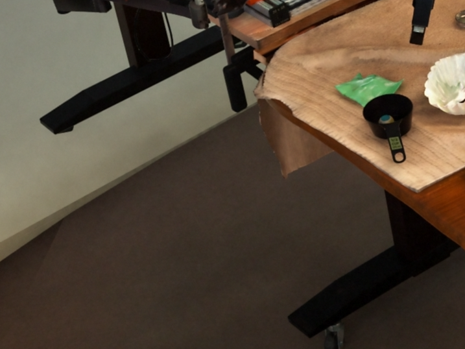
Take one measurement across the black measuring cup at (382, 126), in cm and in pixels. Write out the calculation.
True size ~ 6.6 cm
Endpoints: (368, 125), (409, 129)
Apparent size = sqrt((409 - 368)**2 + (129 - 125)**2) = 41 px
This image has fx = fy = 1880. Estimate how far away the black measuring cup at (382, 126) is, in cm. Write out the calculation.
Depth = focal length * true size / apparent size = 1880 * 6.6 / 41 = 302.6 cm
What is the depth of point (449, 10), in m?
3.335
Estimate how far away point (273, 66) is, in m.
3.271
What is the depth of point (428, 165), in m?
2.930
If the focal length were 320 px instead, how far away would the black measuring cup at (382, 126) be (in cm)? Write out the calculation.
Depth = focal length * true size / apparent size = 320 * 6.6 / 41 = 51.5 cm
